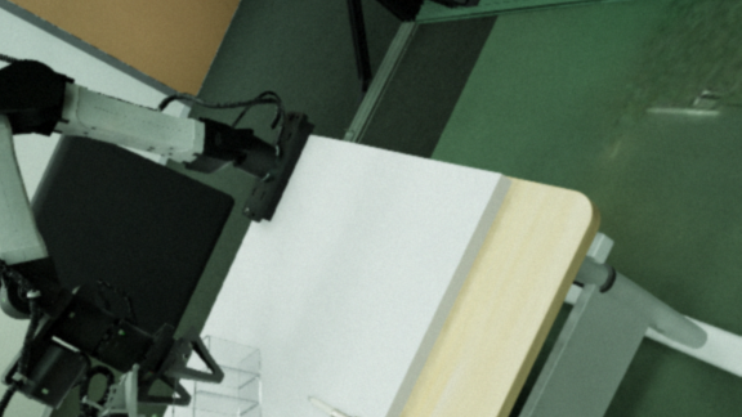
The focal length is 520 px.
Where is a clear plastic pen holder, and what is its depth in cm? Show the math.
Pixel: (205, 403)
Endpoints: (175, 385), (261, 393)
Apparent size = √((261 − 175)² + (393 − 385)²) = 86 px
Real size ≈ 11.9 cm
Depth = focal length × real size ÷ apparent size = 520 × 11.9 ÷ 86 = 72.0 cm
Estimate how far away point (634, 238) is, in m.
1.054
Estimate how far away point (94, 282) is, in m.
1.283
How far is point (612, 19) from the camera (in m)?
1.277
